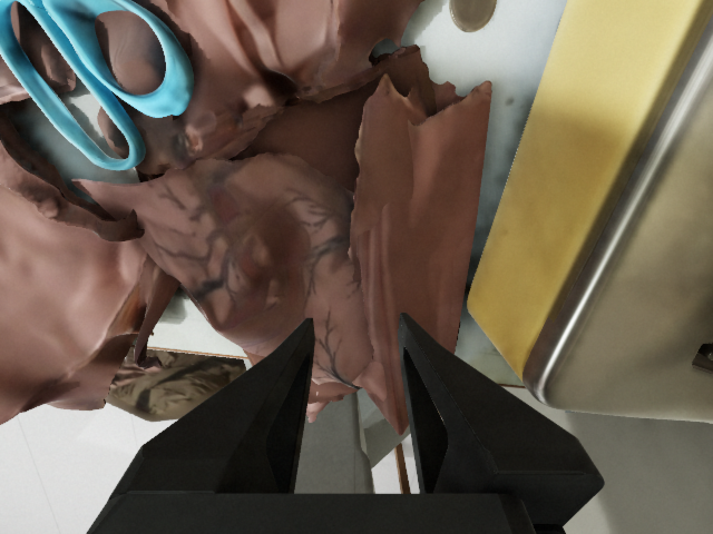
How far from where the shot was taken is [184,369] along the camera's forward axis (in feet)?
3.34

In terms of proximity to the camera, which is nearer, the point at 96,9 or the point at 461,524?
the point at 461,524

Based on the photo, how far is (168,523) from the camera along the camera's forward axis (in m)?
0.04

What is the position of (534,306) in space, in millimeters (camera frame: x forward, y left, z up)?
(128, -83, -18)

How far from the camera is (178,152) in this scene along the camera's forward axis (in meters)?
0.14

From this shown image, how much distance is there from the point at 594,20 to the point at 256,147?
0.548 ft

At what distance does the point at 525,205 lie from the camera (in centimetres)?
14.3

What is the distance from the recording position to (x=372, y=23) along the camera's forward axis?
0.410 feet

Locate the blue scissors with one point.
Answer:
[172,99]

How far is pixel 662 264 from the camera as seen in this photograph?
10.1 centimetres

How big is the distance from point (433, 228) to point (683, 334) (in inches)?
4.52

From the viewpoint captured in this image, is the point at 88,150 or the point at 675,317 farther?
the point at 88,150

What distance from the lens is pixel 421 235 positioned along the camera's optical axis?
0.17m

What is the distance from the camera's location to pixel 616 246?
9.8cm

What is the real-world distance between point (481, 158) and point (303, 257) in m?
0.12

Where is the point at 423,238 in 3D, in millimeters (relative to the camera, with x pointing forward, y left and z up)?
(167, -41, 17)

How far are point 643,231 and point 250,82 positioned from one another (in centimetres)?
17.9
